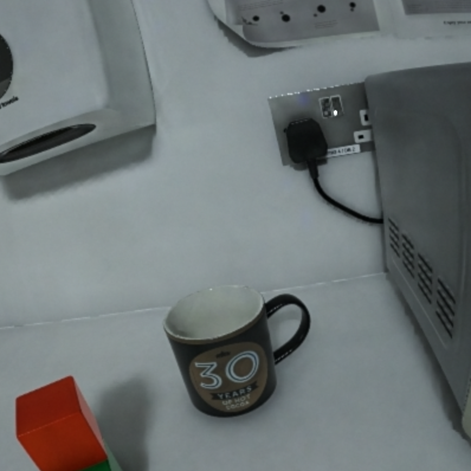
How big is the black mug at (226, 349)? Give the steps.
Real size: about 12.8 cm
Endpoints: (178, 368), (310, 319)
Apparent size = sqrt((310 - 178)^2 + (368 - 319)^2) = 141 px
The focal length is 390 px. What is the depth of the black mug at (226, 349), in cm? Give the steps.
Depth = focal length * real size / apparent size = 390 * 12.8 / 141 = 35.4 cm
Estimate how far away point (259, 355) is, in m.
0.317
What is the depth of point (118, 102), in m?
0.369
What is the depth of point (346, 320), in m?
0.414
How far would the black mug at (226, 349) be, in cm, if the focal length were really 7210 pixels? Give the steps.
Depth = focal length * real size / apparent size = 7210 * 12.8 / 141 = 654.5 cm
